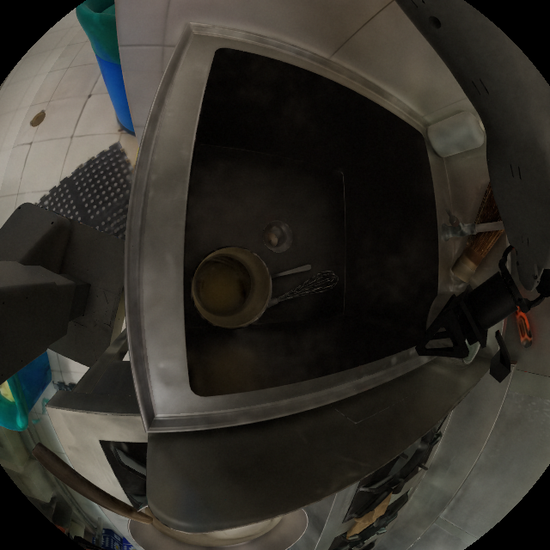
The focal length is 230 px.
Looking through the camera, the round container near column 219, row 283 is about 57cm away.
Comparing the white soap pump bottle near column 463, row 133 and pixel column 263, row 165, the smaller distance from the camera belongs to the white soap pump bottle near column 463, row 133.
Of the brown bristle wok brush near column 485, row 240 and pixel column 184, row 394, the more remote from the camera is the brown bristle wok brush near column 485, row 240.
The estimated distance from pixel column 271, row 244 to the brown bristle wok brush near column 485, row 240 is 57cm.
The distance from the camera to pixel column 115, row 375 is 34cm.
